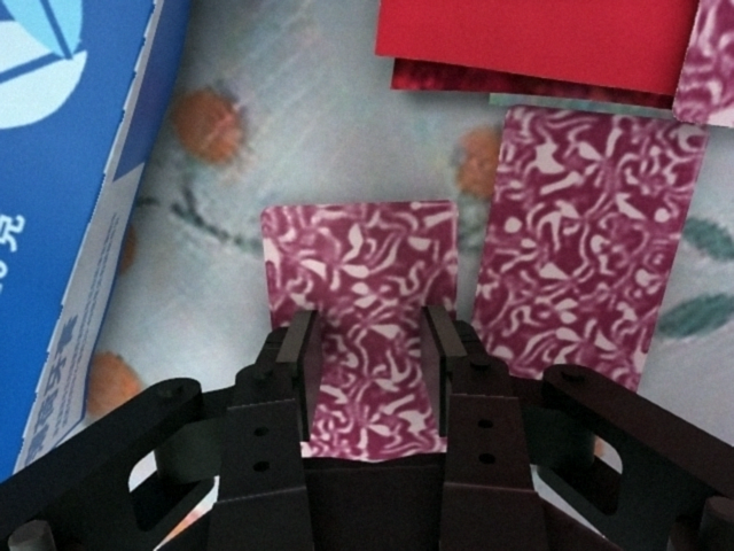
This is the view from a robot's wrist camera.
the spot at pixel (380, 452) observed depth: 0.174 m
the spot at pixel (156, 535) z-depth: 0.099 m
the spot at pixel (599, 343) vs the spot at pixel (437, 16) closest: the spot at pixel (437, 16)
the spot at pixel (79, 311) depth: 0.133 m
